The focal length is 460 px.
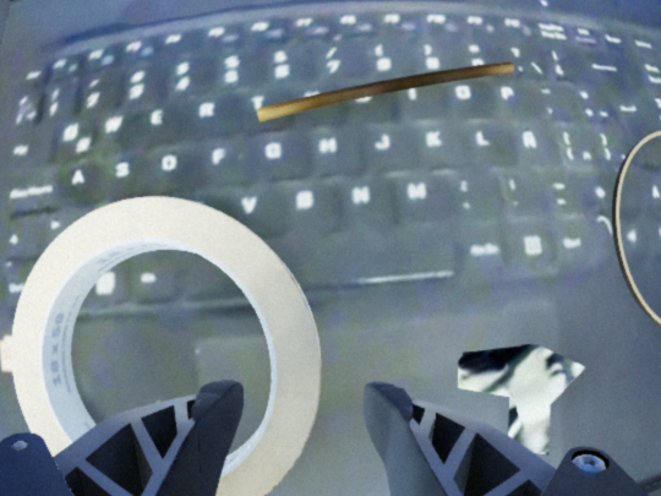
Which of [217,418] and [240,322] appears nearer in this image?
[217,418]

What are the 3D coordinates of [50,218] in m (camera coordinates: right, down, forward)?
(-0.104, -0.011, 0.148)

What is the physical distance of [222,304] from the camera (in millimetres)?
146

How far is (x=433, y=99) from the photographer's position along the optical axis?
15.6cm

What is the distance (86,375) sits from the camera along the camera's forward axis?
0.466 ft

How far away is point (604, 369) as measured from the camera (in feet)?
0.48

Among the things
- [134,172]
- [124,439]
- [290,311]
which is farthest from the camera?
[134,172]

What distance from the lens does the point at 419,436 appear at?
7.5cm

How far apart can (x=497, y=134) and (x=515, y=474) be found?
0.411 ft

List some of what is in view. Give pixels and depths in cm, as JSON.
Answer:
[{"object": "thin brown stick", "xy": [421, 78], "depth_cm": 15.3}, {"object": "white tape roll", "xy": [124, 233], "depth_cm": 12.9}]

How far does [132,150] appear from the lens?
15.2 centimetres

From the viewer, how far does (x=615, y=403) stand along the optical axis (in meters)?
0.14

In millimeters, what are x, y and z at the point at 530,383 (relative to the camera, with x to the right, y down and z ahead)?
(67, 45, 139)

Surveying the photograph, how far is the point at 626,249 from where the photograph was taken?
151 mm

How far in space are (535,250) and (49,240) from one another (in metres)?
0.18

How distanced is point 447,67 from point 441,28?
0.71 inches

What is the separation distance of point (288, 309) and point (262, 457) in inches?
1.75

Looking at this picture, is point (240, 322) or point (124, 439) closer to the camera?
point (124, 439)
